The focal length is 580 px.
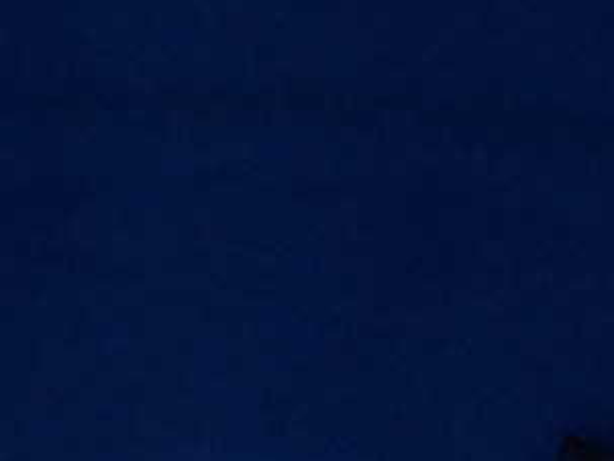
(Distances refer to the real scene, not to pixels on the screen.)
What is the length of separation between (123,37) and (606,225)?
0.065 m

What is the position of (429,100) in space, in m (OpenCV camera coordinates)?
(0.017, -0.018, 0.082)

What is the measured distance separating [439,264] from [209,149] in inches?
1.48

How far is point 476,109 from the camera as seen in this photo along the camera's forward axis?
7.8 cm

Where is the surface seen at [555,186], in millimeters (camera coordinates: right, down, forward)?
(28, -5, 69)

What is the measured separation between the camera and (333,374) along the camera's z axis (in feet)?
0.322

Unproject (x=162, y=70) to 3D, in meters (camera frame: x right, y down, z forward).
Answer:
(-0.021, -0.023, 0.082)

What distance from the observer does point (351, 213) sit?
0.294ft

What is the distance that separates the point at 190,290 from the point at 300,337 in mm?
20

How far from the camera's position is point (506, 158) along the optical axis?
2.92 inches

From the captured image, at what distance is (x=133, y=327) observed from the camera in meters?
0.091

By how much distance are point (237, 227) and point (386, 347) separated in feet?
0.099

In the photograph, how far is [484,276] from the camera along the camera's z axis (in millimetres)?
81

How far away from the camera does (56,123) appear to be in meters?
0.074

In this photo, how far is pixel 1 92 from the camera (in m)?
0.069

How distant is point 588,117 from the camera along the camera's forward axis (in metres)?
0.067
